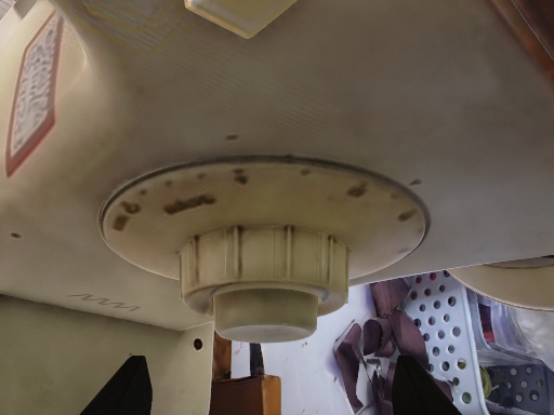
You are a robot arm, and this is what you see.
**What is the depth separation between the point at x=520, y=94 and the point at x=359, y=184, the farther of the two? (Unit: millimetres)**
22 millimetres.

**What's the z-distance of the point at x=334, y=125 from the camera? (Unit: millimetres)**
86 millimetres.

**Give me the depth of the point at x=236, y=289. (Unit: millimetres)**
111 millimetres.

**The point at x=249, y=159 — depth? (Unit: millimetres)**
95 millimetres.

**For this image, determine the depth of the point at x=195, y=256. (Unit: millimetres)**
114 millimetres.

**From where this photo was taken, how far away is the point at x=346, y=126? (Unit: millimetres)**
86 millimetres.

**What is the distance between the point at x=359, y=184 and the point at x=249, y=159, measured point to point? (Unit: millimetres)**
22 millimetres.

